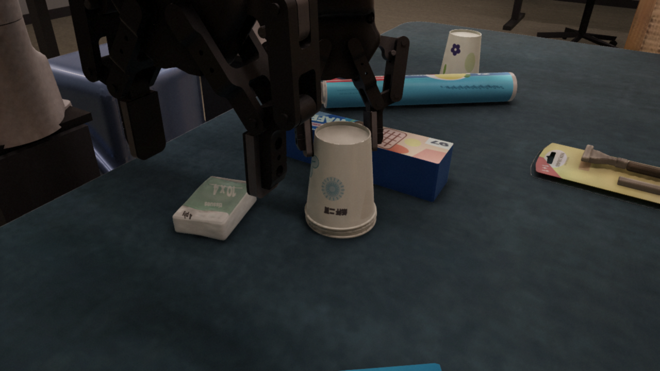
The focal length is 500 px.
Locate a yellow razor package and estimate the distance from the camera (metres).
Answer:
(623, 182), 0.555 metres

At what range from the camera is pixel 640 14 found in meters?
1.069

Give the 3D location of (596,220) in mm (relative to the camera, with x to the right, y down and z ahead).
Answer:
(274, 36, 510)

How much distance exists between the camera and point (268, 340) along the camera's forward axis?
368mm

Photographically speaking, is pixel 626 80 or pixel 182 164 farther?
pixel 626 80

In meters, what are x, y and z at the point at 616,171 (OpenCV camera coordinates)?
(0.338, -0.017, 0.587)

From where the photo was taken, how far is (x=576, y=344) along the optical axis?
37.0 centimetres

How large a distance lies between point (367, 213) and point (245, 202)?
0.124 metres

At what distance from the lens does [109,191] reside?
54.1 cm

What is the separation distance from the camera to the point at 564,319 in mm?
392

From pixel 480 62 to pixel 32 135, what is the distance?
0.776m

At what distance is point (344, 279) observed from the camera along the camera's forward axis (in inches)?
16.80

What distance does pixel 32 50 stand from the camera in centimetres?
63.4

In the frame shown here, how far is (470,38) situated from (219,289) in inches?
23.45

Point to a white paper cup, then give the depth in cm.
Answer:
(364, 230), 48.3 cm

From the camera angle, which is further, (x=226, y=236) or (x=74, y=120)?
(x=74, y=120)

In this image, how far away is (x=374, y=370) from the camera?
285 millimetres

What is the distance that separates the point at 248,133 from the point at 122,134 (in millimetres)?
633

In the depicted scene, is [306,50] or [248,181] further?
[248,181]
